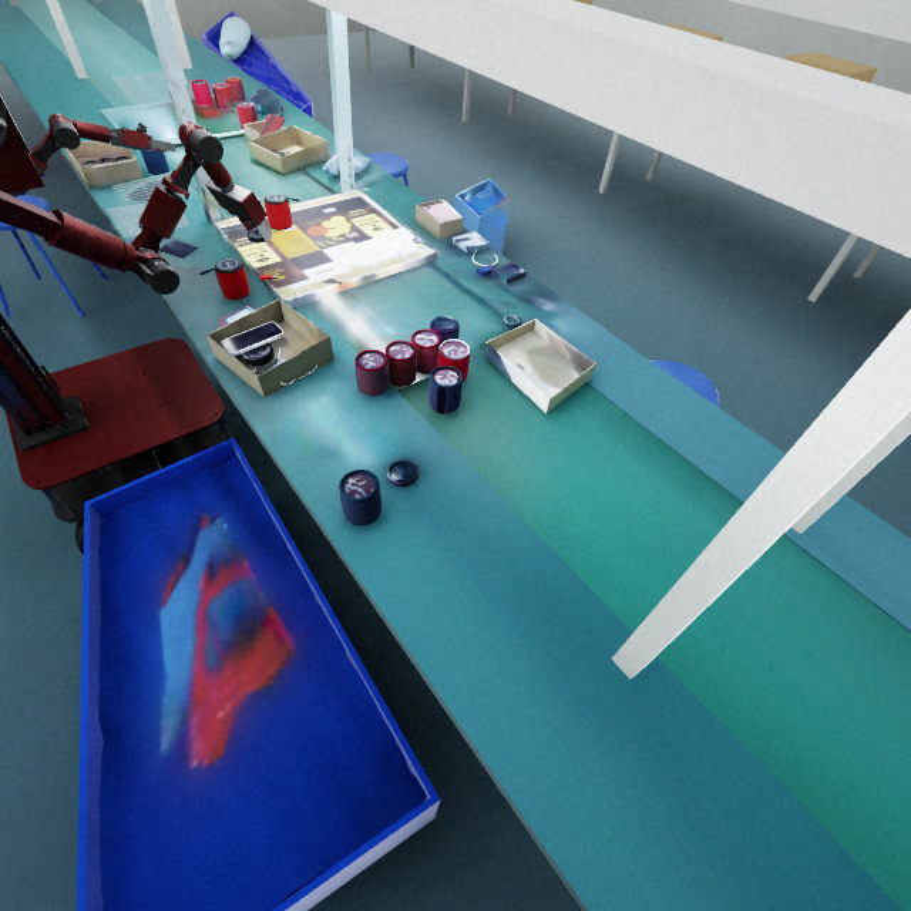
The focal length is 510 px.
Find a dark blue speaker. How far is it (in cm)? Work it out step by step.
Location: (356, 484)
Opposite edges: (360, 469), (360, 525)
Size in pixels = 525 − 469 = 56 px
Real size ≈ 10.6 cm
Depth = focal length × real size / size in pixels = 510 × 10.6 / 56 = 96.5 cm
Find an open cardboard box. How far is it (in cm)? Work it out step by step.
Location: (286, 144)
Opposite edges: (252, 163), (320, 138)
Size in pixels = √((320 − 252)² + (163 − 138)²) = 72 px
Real size ≈ 29.5 cm
Depth = focal length × real size / size in pixels = 510 × 29.5 / 72 = 209.0 cm
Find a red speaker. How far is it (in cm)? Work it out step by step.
Location: (369, 373)
Opposite edges: (371, 350), (371, 397)
Size in pixels = 397 − 350 = 47 px
Real size ≈ 11.0 cm
Depth = focal length × real size / size in pixels = 510 × 11.0 / 47 = 119.4 cm
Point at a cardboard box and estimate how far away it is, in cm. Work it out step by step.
Location: (296, 352)
Opposite edges: (230, 369), (314, 323)
Size in pixels = √((314 − 230)² + (369 − 323)²) = 96 px
Real size ≈ 23.3 cm
Depth = focal length × real size / size in pixels = 510 × 23.3 / 96 = 123.8 cm
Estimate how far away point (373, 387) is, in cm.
120.6
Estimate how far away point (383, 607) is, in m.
0.898
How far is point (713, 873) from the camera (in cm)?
68.7
